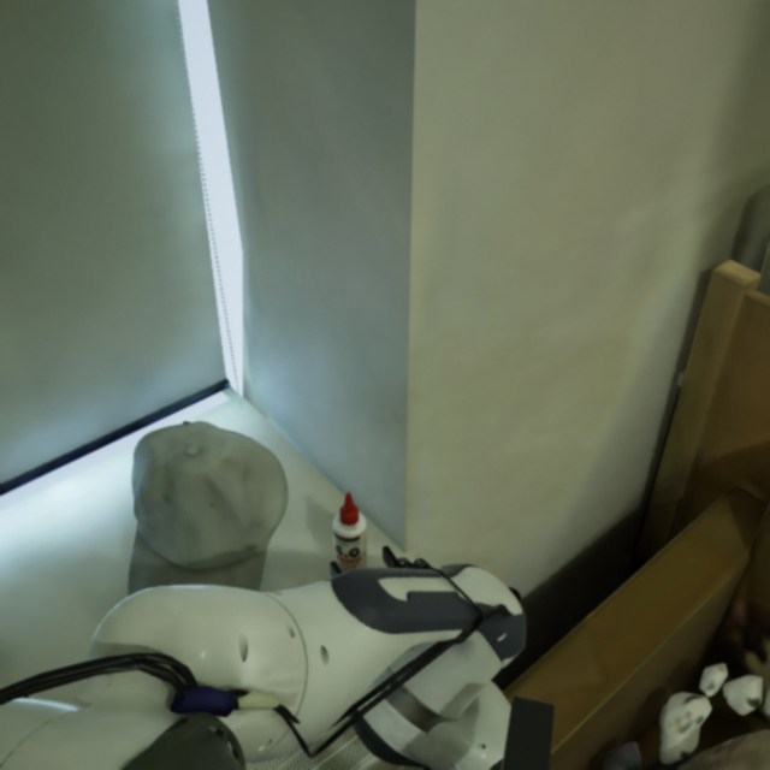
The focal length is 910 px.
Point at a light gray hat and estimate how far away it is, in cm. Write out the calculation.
Pixel: (170, 463)
Edge pixels: (133, 507), (284, 512)
Span in pixels = sqrt((284 - 133)**2 + (512 - 507)**2) = 151 px
Actual span ~ 18.1 cm
Distance = focal length * actual span / span in pixels = 910 * 18.1 / 151 = 109.1 cm
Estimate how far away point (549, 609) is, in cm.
165.7
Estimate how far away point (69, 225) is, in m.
1.116
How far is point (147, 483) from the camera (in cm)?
105.6
